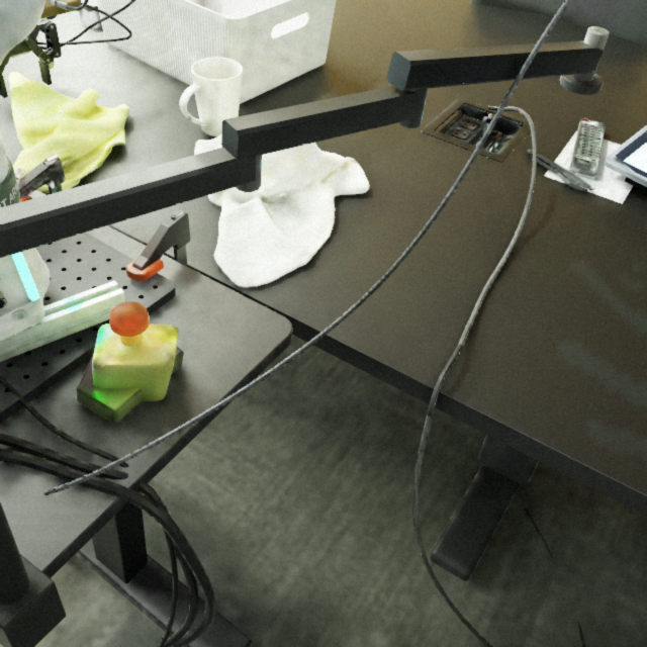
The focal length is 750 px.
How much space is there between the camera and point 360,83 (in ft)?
4.716

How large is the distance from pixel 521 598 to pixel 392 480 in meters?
0.356

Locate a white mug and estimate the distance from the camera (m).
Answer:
[211, 103], 1.199 m

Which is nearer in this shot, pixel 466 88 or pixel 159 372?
pixel 159 372

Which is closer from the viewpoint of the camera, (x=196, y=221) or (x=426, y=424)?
(x=426, y=424)

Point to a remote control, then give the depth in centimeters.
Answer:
[589, 136], 131.1 centimeters

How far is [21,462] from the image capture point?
700 millimetres

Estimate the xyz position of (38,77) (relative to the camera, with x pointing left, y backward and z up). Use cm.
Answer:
(51.7, -135.7, 44.8)

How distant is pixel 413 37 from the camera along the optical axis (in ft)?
5.289

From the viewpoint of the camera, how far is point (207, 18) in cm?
123.7

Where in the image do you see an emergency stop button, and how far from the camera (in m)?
[130,372], 0.731 m

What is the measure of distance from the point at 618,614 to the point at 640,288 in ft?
2.513

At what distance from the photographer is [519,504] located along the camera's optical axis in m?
1.636

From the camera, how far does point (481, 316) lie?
3.213 ft

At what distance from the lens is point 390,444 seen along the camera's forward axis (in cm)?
172.8

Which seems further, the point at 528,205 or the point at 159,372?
the point at 528,205

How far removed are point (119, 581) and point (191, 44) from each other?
0.983 metres

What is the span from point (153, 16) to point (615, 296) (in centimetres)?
91.8

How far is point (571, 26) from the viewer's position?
1.726 metres

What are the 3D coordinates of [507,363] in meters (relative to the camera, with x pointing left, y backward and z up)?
(-0.228, -0.921, -0.049)
